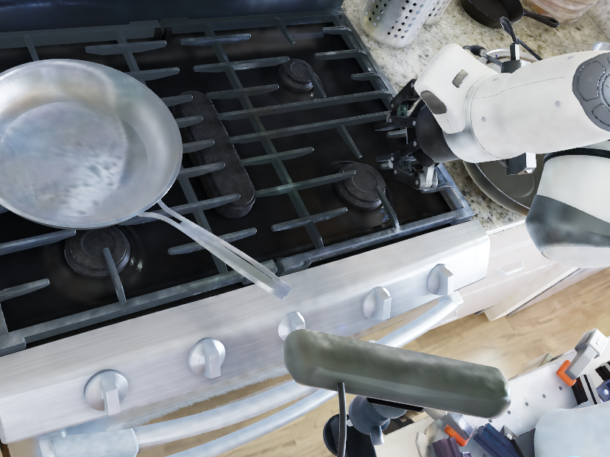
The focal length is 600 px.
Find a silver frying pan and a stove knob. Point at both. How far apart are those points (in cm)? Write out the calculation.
Silver frying pan: pixel (100, 125), depth ≈ 83.9 cm
Stove knob: pixel (382, 299), depth ≈ 85.0 cm
Gap across the image ≈ 46.3 cm
Depth gap = 85.0 - 83.9 = 1.1 cm
Straight-line distance = √(gap across the image² + depth gap²) = √(46.3² + 1.1²) = 46.3 cm
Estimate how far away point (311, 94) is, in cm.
108.3
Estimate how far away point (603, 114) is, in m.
0.506
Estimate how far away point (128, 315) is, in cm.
74.9
